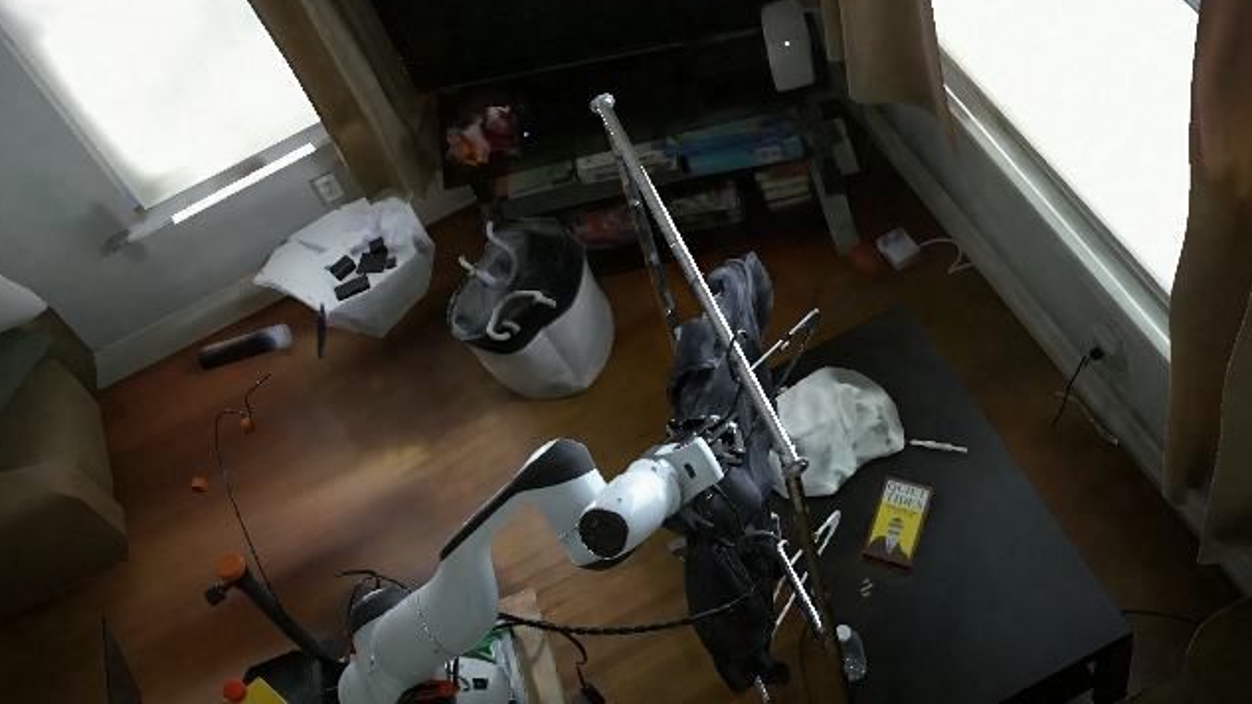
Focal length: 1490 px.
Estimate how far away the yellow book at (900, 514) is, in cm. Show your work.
Actual span ≈ 19.0 cm
Edge pixels: (886, 563), (910, 482)
Span in pixels = √((910 − 886)² + (563 − 482)²) = 84 px
Depth = focal length × actual span ÷ span in pixels = 1490 × 19.0 ÷ 84 = 337.0 cm
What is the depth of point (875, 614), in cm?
309.1
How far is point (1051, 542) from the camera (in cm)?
310.1
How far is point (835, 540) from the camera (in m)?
3.206
